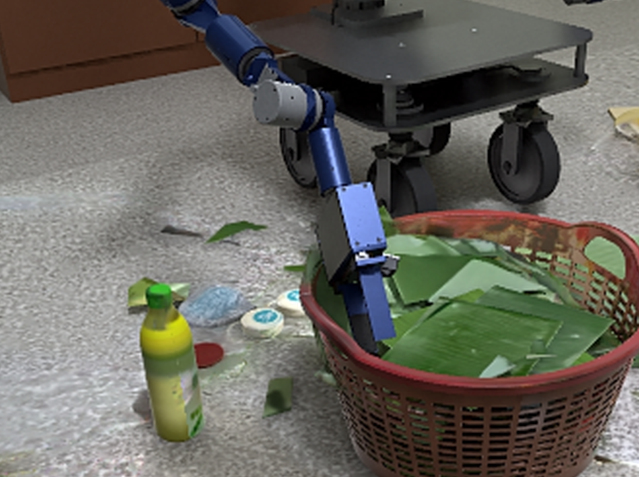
How far should the jaws open to grab the yellow bottle at (x=175, y=402)? (in metres)
Answer: Approx. 0.07 m
How far into the scene is the yellow bottle at (x=175, y=402), counting from the camera? (in metres)
Answer: Approx. 1.20 m
What distance is the red plastic basket at (x=441, y=225) from the camera at? (in metres)
Answer: Approx. 1.33 m
